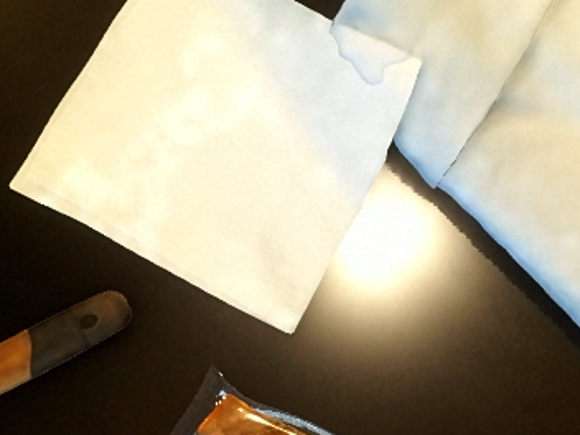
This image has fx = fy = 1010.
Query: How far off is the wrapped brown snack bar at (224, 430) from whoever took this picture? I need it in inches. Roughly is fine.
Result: around 19 inches
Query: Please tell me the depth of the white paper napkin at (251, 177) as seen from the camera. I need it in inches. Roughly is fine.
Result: around 22 inches
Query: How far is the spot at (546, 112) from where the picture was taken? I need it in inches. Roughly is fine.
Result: around 22 inches
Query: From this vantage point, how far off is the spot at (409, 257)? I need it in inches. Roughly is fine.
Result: around 21 inches
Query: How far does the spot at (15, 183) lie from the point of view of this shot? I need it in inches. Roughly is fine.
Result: around 21 inches
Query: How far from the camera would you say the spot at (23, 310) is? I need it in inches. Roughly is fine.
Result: around 20 inches
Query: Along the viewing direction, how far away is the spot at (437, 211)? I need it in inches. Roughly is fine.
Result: around 22 inches
